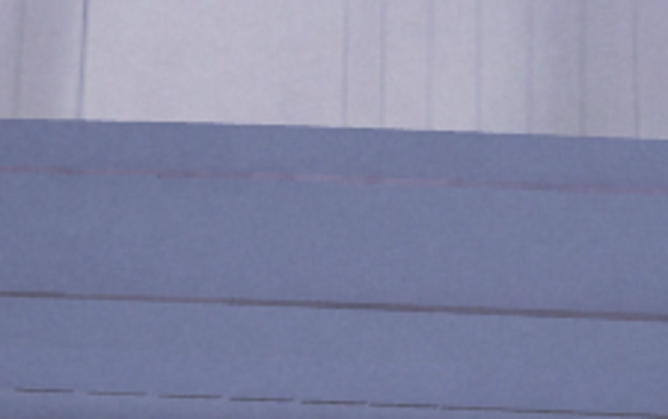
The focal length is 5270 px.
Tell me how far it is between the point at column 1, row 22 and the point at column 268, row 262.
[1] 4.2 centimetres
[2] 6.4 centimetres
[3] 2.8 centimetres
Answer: 2
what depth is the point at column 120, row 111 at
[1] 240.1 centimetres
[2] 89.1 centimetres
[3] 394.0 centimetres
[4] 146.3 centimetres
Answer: 2
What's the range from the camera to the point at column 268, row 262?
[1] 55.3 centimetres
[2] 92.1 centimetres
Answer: 2
